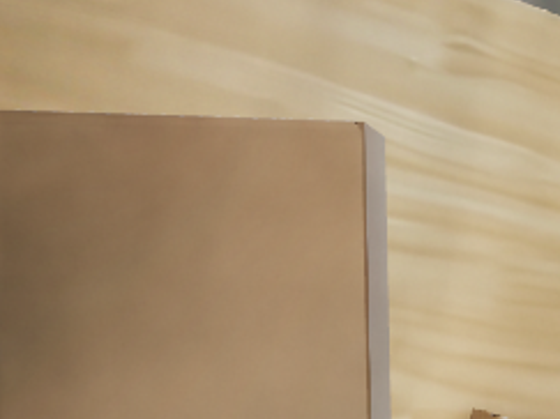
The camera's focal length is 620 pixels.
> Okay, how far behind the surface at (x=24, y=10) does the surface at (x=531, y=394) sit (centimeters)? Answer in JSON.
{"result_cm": 11.7}
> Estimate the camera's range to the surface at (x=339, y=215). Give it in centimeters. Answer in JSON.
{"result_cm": 20.0}
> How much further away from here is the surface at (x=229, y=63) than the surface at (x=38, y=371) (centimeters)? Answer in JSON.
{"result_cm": 12.9}
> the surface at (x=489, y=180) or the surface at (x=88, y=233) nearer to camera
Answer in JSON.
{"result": "surface at (x=88, y=233)"}
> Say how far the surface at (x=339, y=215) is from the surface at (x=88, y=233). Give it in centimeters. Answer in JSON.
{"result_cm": 7.9}
